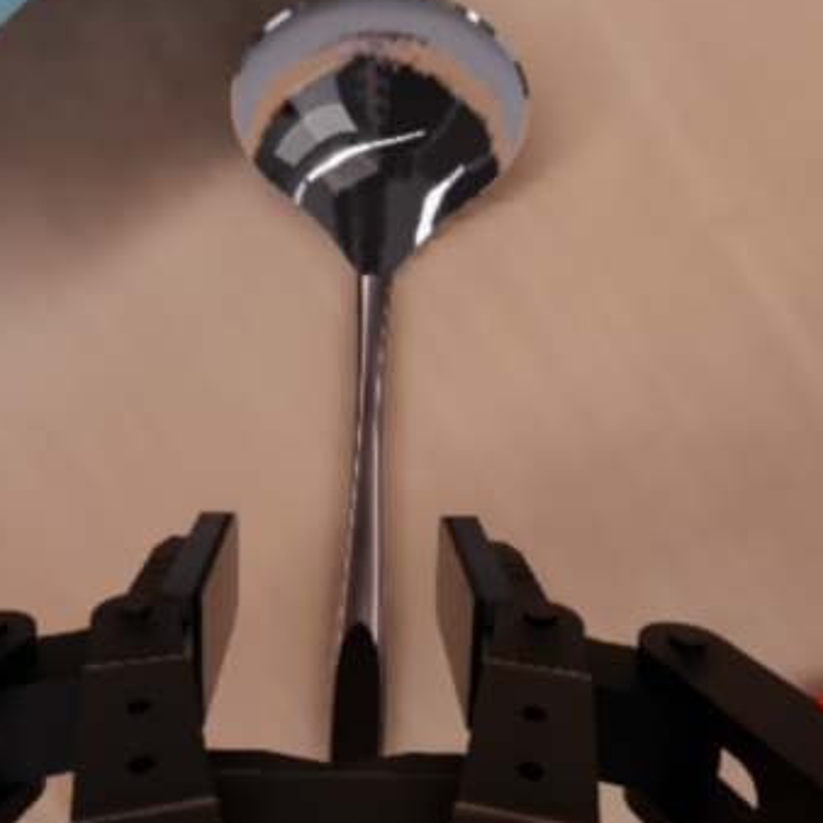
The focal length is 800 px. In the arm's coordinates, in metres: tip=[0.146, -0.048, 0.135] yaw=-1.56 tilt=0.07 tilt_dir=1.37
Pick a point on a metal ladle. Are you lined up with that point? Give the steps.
Metal ladle: pixel (410, 86)
Where the gripper would land: (357, 450)
Error right in the image: about 0.012 m
Error up in the image: about 0.100 m
Image right, in the arm's axes = (cos(yaw), sin(yaw)) = (cos(-1.56), sin(-1.56)) = (0.011, -1.000)
Image up, in the arm's axes = (-sin(yaw), cos(yaw)) = (1.000, 0.011)
Move = error right * image right + error up * image up = 0.012 * (0.011, -1.000) + 0.100 * (1.000, 0.011) = (0.100, -0.011) m
New position = tip + move = (0.146, -0.048) + (0.100, -0.011) = (0.246, -0.059) m
Distance to move = sqrt(0.100^2 + (-0.011)^2) = 0.101 m
Lined up (within 0.02 m)? 0.101 >= 0.02, so no
